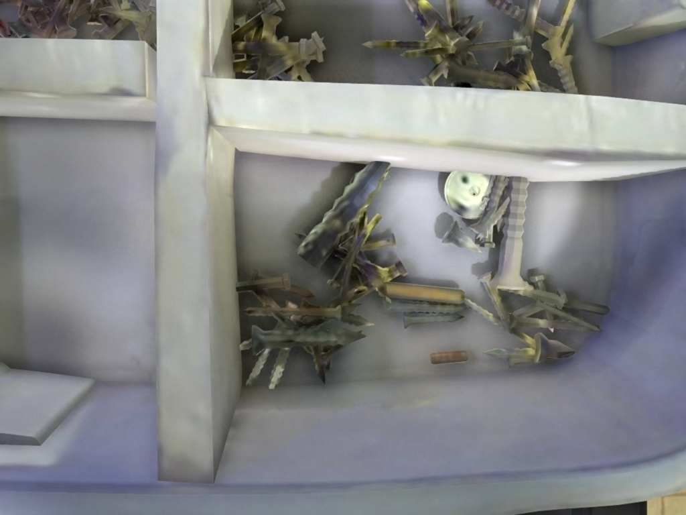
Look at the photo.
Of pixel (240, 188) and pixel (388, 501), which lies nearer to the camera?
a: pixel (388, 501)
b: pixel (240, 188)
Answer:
a
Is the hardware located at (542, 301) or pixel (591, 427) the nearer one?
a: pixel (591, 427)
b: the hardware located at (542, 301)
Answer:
a
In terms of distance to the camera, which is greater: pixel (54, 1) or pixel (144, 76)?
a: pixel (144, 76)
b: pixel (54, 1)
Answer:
b
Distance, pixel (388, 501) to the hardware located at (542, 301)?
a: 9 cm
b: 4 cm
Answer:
a
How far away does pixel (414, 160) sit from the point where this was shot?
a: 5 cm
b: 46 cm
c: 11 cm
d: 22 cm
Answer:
d
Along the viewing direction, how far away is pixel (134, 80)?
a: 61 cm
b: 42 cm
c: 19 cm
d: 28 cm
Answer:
c
